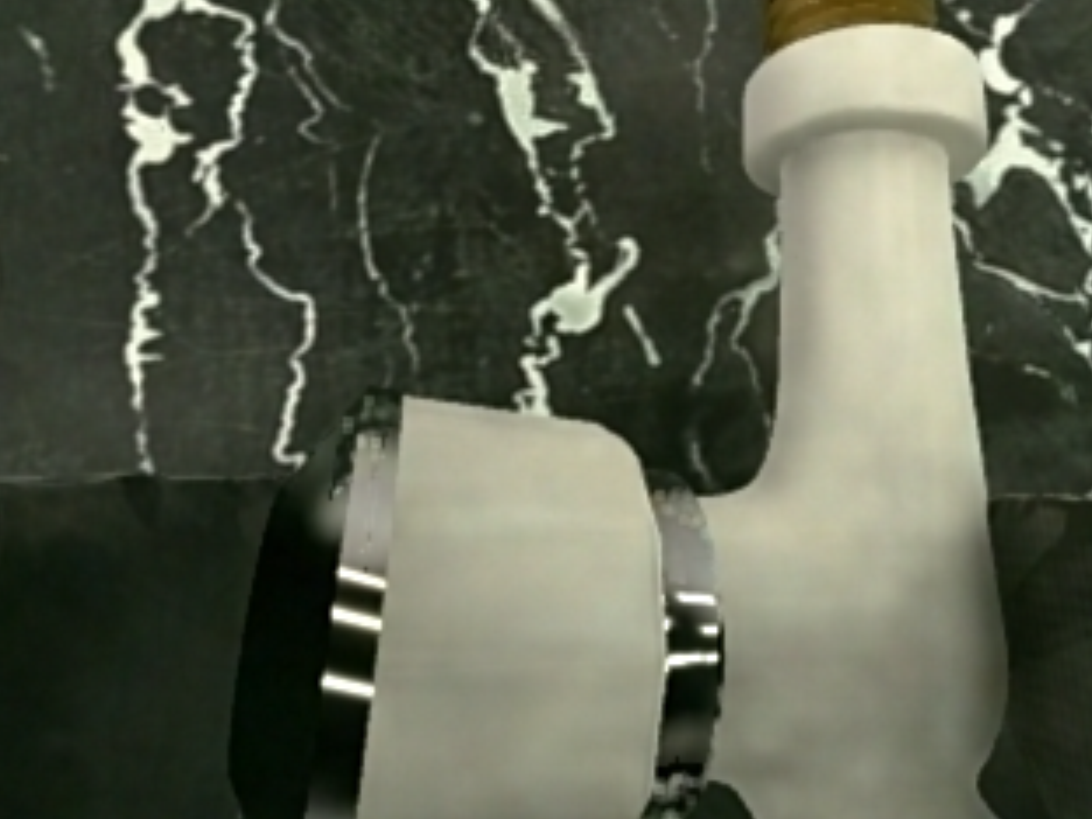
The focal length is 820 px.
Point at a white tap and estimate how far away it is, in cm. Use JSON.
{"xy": [603, 666], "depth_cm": 5.6}
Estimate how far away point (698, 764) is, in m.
0.062
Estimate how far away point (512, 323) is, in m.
0.143
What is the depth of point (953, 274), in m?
0.087
